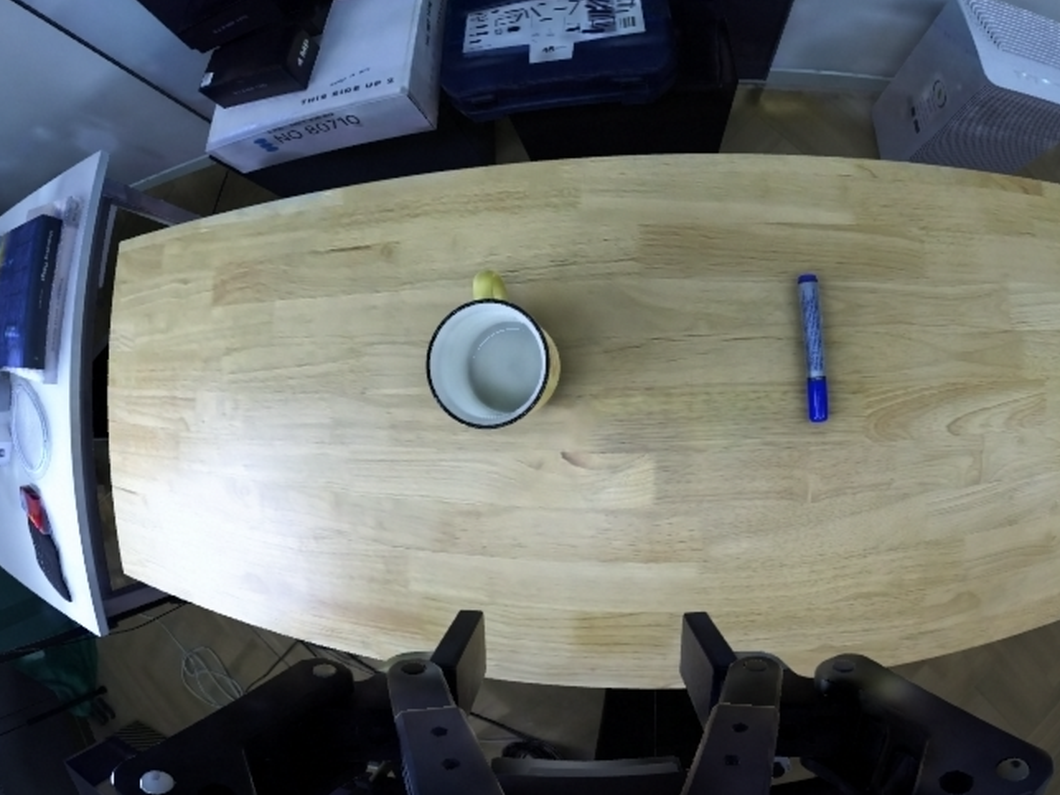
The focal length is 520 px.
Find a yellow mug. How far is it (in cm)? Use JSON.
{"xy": [506, 363], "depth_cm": 45.0}
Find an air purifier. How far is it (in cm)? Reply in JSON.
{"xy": [947, 91], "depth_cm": 72.0}
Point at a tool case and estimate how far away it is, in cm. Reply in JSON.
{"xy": [534, 56], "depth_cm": 71.0}
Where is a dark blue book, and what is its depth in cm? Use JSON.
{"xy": [37, 269], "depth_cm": 47.1}
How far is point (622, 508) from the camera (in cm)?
43.9
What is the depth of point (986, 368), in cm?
39.6
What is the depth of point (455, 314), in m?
0.381
